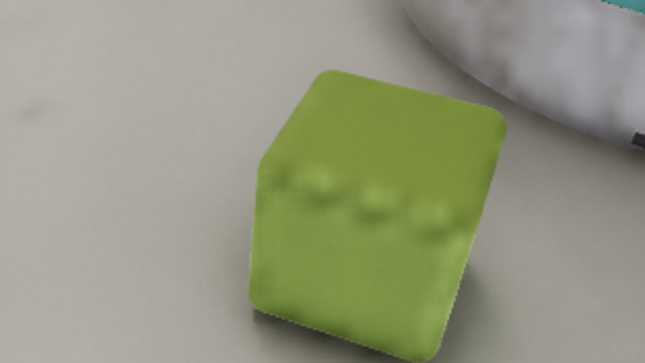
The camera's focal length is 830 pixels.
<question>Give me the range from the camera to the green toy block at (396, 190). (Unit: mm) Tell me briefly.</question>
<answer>Its depth is about 96mm.</answer>
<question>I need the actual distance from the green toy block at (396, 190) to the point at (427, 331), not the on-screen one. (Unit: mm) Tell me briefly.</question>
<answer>It's about 20mm.</answer>
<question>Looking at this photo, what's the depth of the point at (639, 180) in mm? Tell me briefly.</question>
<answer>Close to 149mm.</answer>
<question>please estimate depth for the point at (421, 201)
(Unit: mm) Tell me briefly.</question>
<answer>About 95mm from the camera.</answer>
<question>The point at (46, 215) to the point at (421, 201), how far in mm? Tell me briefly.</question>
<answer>62mm</answer>
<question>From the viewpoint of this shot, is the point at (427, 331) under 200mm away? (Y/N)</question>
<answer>Y</answer>
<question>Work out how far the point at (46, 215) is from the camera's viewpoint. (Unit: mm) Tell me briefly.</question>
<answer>Its depth is about 125mm.</answer>
